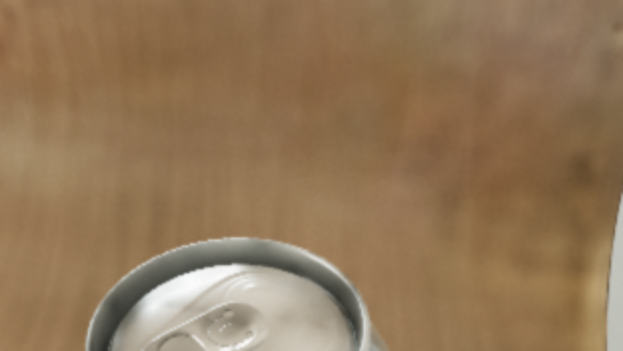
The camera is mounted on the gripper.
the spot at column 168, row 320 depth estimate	15.8 cm.
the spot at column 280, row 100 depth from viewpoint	33.6 cm.
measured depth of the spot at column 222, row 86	33.7 cm.
